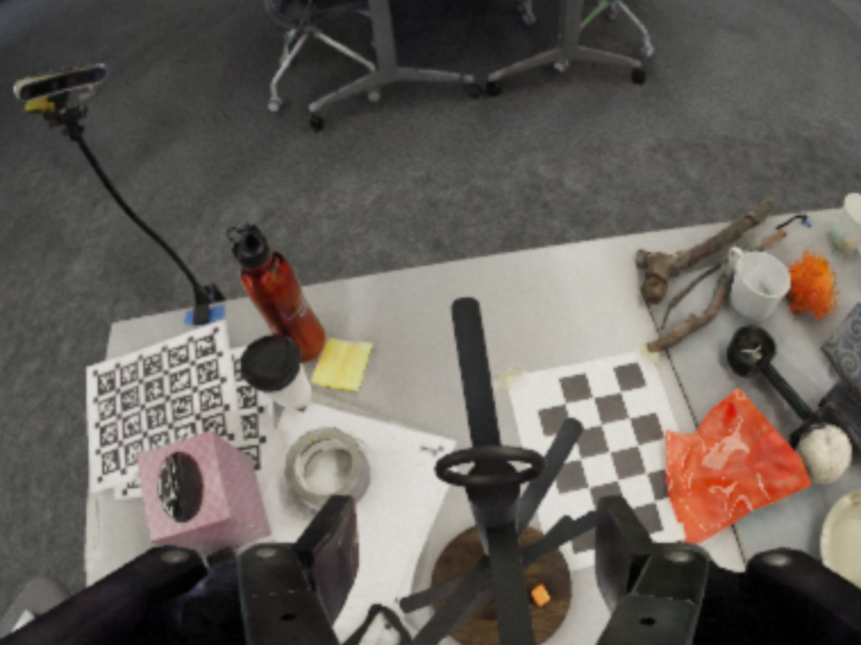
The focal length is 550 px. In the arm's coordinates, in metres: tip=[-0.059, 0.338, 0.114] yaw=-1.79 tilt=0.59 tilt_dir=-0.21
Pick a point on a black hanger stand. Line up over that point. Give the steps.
Black hanger stand: pixel (464, 587)
Spot straight below the gripper: (486, 572)
Offset right in the picture ~ -0.011 m
Offset up in the picture ~ -0.009 m
Picture right, in the arm's axes = (cos(yaw), sin(yaw)) = (cos(-1.79), sin(-1.79)) = (-0.217, -0.976)
Picture up, in the arm's axes = (-sin(yaw), cos(yaw)) = (0.976, -0.217)
Move = offset right * picture right + offset up * picture up = -0.011 * (-0.217, -0.976) + (-0.009) * (0.976, -0.217) = (-0.006, 0.013) m
New position = tip + move = (-0.059, 0.338) + (-0.006, 0.013) = (-0.065, 0.351) m
Length of the move = sqrt((-0.006)**2 + 0.013**2) = 0.014 m
Lined up to begin with (within 0.02 m)? 0.014 < 0.02, so yes
